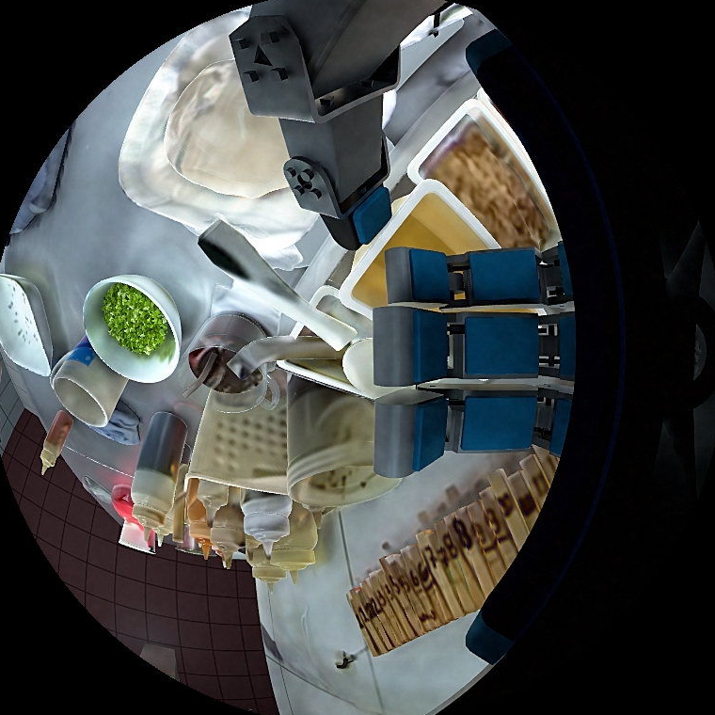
(1) Compare the long utensil at <230, 251> with the dark sauce squeeze bottle at <155, 452>: which one is closer to the camera?
Solution: The long utensil.
(2) please estimate depth for the spot at <154, 384>
(Unit: centimetres) Roughly is fine. Say it as you would aloud.
Solution: Twenty-six centimetres.
(3) Can you tell how far the spot at <279, 156> is from the camera? (Unit: centimetres) Roughly is fine. Say it as you would aloud.
Solution: Eleven centimetres.
(4) Using depth, how far is the dark sauce squeeze bottle at <155, 452> from the long utensil at <230, 251>? (Unit: centimetres) Roughly is fine. Say it as you would aloud.
Solution: Thirty-one centimetres.
(5) What's the depth of the spot at <466, 145> in this frame? (Unit: centimetres) Roughly is fine. Say it as you would aloud.
Solution: Eleven centimetres.
(6) Could you estimate how far the spot at <83, 287> is from the camera? (Unit: centimetres) Roughly is fine. Say it as you would aloud.
Solution: Fifteen centimetres.
